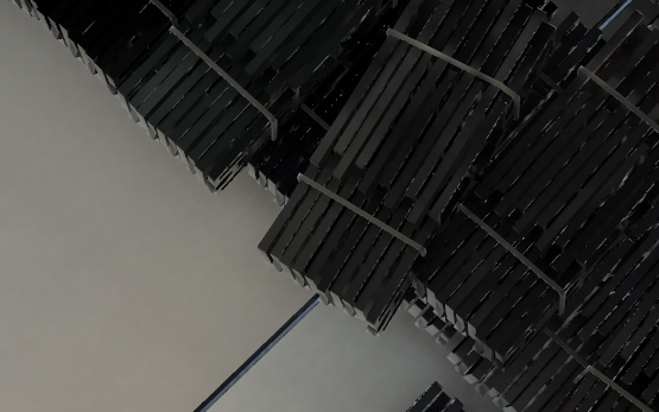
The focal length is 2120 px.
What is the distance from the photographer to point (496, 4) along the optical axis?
739 millimetres

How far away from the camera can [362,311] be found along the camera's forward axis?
0.72 metres

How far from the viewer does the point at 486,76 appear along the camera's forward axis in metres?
0.73

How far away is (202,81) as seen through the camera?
732mm

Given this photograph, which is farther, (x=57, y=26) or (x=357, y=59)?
(x=357, y=59)

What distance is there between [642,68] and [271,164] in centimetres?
14.0

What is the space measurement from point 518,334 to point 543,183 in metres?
0.05

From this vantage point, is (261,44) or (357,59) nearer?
(261,44)

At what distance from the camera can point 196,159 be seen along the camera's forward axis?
729mm

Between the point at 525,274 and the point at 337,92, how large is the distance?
0.10 metres

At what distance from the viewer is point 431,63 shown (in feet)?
2.42

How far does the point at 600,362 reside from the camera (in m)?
0.73

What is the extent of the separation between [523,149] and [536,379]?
8.9cm

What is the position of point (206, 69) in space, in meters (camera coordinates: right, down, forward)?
(-0.043, -0.047, 0.733)

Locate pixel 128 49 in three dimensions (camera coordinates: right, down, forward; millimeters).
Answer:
(-69, -54, 731)

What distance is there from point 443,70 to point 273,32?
0.203 feet

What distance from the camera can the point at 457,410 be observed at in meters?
0.76

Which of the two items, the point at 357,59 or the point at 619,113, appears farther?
the point at 357,59

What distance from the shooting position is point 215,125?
734 mm

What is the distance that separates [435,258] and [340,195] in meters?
0.04

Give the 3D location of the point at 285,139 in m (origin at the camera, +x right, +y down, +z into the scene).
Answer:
(-0.016, -0.024, 0.780)
